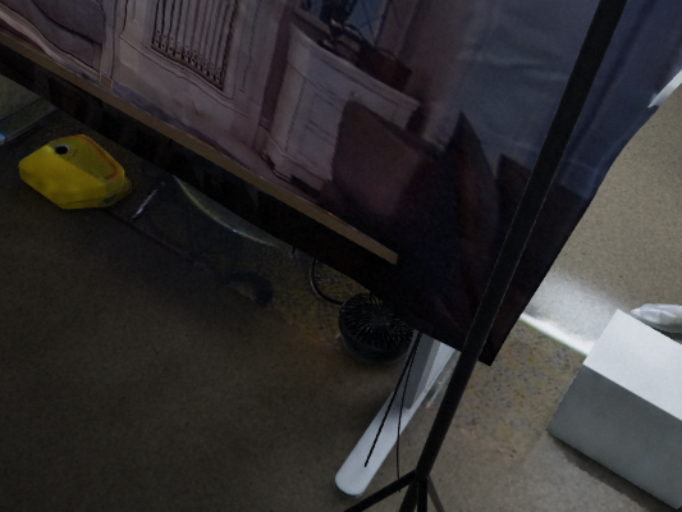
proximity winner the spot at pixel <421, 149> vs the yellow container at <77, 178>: spot at pixel <421, 149>
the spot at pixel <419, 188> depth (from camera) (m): 1.3
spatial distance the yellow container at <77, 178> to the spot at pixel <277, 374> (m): 0.8
